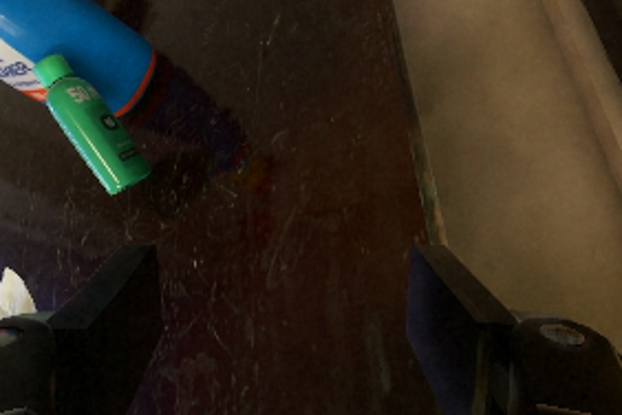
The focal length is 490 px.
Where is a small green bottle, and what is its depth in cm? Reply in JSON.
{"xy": [93, 115], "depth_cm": 32.0}
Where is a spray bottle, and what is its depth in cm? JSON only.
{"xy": [5, 9], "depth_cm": 30.7}
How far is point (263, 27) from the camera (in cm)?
34.1
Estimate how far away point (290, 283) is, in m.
0.256
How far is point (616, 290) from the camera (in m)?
0.278
